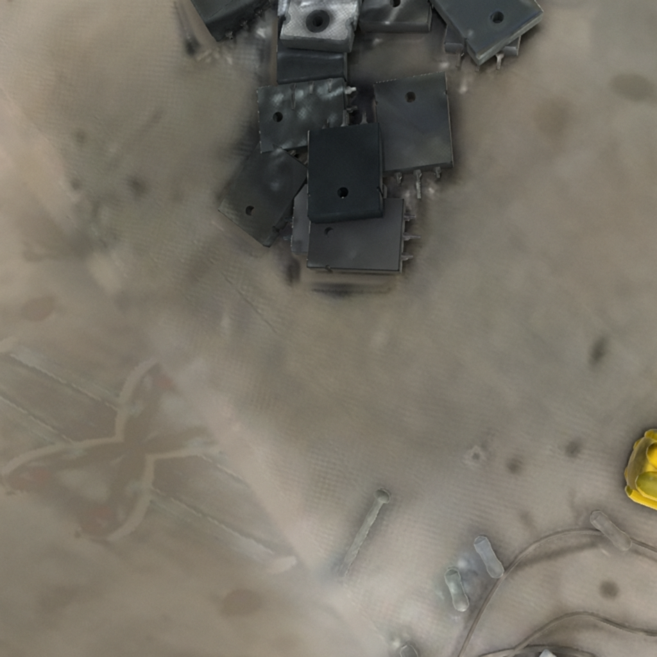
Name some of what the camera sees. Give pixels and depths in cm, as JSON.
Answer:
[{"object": "transistor", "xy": [373, 247], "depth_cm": 17.8}]

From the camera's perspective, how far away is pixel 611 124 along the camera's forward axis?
174mm

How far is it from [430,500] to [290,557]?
4.4 cm

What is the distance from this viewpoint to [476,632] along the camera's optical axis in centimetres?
17.4

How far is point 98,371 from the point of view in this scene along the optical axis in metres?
0.20

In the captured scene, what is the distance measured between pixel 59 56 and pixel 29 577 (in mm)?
168

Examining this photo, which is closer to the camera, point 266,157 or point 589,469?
point 589,469

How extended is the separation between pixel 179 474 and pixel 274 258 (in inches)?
2.79

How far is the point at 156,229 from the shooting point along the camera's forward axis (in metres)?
0.20

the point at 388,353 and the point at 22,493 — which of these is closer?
the point at 388,353

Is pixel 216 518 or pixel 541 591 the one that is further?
pixel 216 518

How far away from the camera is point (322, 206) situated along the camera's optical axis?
0.18 metres

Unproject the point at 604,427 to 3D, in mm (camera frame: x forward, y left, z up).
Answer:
(170, -72, -26)

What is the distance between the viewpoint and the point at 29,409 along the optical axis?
0.21 meters

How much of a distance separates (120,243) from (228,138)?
47 mm

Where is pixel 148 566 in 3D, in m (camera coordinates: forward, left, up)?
(0.197, 0.054, -0.072)

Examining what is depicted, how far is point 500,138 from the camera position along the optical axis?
18.0 centimetres

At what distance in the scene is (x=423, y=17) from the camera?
182 mm
